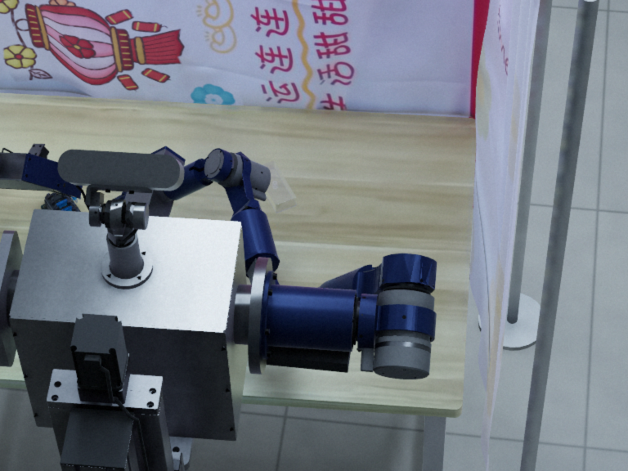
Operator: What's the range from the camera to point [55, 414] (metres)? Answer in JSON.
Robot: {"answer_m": 2.39}
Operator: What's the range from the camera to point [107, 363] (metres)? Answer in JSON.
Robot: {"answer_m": 2.29}
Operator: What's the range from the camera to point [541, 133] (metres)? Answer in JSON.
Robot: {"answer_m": 4.30}
